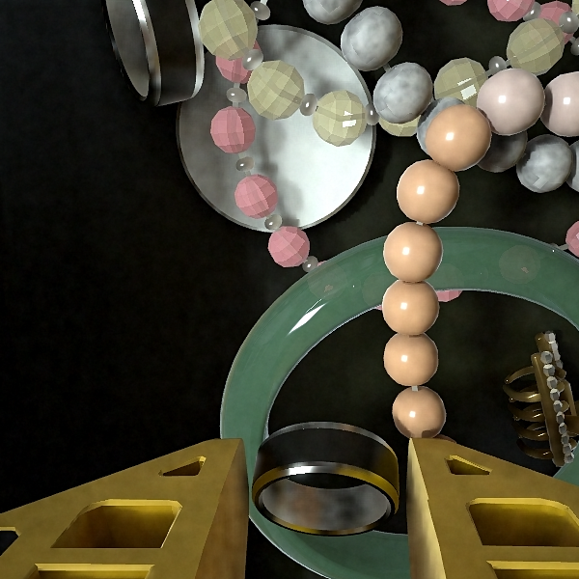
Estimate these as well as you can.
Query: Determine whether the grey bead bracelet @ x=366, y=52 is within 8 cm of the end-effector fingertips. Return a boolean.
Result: true
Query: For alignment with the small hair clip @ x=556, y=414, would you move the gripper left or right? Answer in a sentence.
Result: Compared with the jaws, the small hair clip @ x=556, y=414 is off to the right.
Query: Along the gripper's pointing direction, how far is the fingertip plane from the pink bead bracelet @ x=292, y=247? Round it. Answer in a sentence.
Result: The pink bead bracelet @ x=292, y=247 lies ahead of the gripper tips, along the gripper axis, by 2 cm.
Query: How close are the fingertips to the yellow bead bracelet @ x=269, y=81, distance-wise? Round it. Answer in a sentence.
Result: The gap from the gripper tips to the yellow bead bracelet @ x=269, y=81 is around 5 cm.
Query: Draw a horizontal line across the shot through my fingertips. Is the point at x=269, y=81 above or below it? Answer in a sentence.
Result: The point at x=269, y=81 appears above the fingertips in the shot.
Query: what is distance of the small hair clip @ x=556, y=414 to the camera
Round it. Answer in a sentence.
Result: The picture puts the small hair clip @ x=556, y=414 at a depth of 11 cm.
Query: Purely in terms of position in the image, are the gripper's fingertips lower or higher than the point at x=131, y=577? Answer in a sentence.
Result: In the image, the gripper's fingertips appear higher than the point at x=131, y=577.
